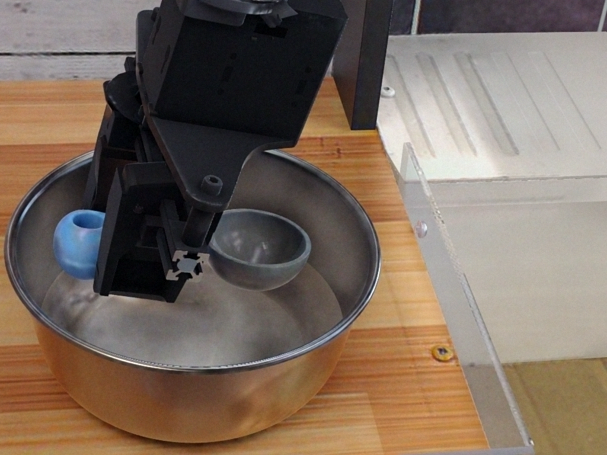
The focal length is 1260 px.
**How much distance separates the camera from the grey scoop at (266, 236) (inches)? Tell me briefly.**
About 17.2 inches.

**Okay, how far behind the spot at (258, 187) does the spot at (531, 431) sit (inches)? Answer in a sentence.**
My estimate is 5.0 inches.

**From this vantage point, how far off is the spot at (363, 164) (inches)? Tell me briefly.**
Around 20.8 inches.

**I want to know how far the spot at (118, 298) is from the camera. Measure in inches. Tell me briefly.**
About 17.7 inches from the camera.

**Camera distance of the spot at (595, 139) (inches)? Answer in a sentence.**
I'd estimate 21.9 inches.

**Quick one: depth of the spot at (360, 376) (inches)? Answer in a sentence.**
The camera is 16.9 inches from the spot at (360, 376).

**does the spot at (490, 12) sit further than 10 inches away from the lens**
Yes

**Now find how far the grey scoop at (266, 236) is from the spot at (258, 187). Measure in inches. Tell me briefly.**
1.0 inches

